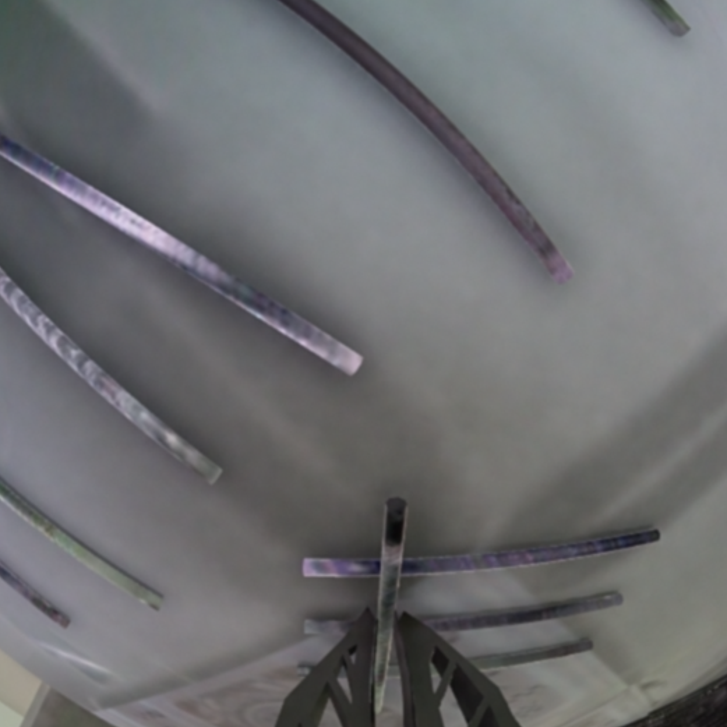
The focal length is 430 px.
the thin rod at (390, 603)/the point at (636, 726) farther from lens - The point at (636, 726).
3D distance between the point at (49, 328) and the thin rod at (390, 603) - 10.8 cm.
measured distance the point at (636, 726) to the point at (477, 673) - 27.3 cm.
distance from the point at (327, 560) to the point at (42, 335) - 9.2 cm.
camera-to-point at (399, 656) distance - 9.3 cm.
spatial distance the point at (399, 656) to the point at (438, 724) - 2.8 cm.
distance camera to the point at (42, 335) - 7.9 cm.
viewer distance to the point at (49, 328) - 7.9 cm.
